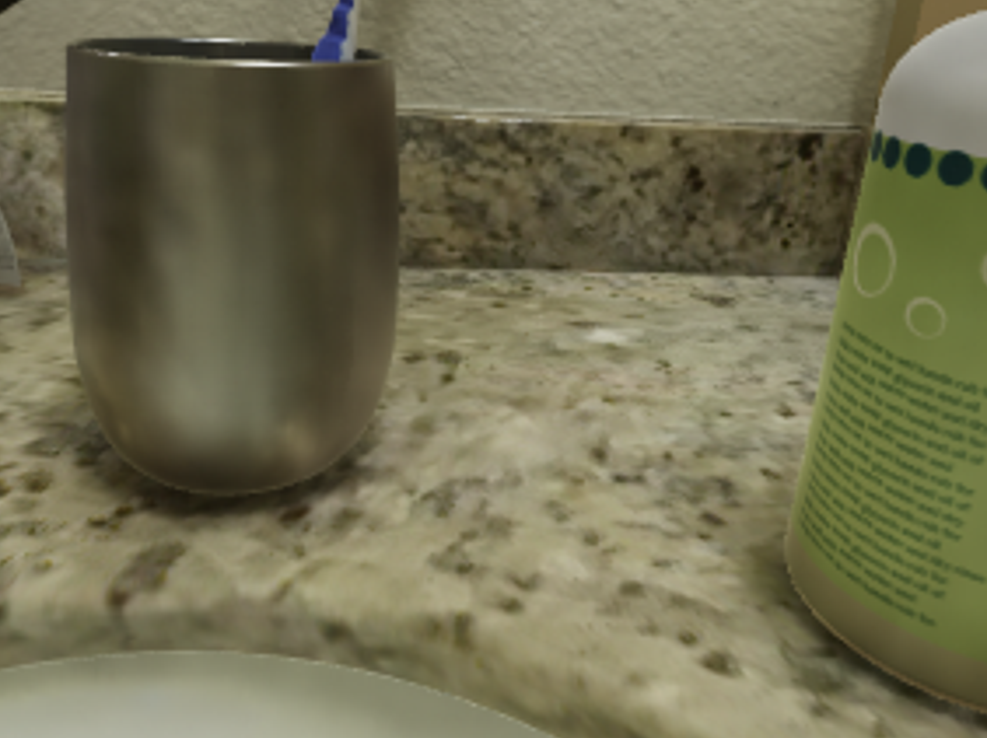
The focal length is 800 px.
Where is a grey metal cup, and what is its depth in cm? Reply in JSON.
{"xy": [292, 250], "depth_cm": 17.8}
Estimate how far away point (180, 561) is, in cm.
18.2
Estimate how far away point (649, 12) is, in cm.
38.4
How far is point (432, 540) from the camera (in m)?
0.194
